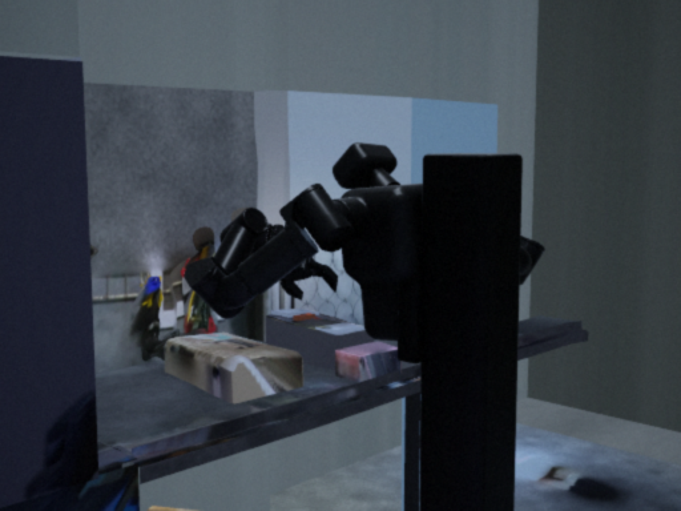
Tell me the distance between the camera and point (325, 365). Tell me briefly. Point (325, 365) appears at a camera distance of 254 cm.
Find which of point (406, 238) and the beige box at (205, 359) lies farther from the camera. Use a full sentence. Between point (406, 238) and the beige box at (205, 359), the greater distance from the camera belongs to the beige box at (205, 359).
please estimate depth for the pink box at (346, 370)
Use a full sentence. From where the picture was taken, the pink box at (346, 370) is about 242 cm away.
Find the distance between point (422, 443) and the camera. Tell me briefly. From the lens, point (422, 443) is about 207 cm away.
Depth estimate for point (463, 430), please. Tell me briefly. Measured from the camera, point (463, 430) is 199 cm away.
